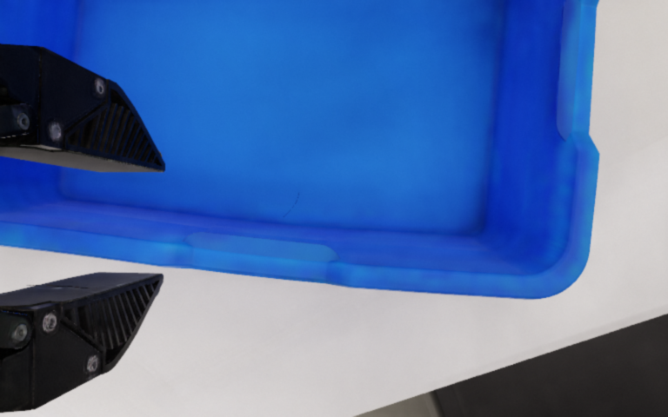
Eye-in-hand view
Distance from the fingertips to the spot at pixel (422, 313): 19 centimetres.
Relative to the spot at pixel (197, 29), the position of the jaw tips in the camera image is lower.
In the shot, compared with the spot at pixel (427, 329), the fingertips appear higher.
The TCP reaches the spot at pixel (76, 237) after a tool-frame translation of 5 centimetres left, 1 centimetre down and 4 centimetres forward.
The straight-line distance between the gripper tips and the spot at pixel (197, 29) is 17 centimetres.
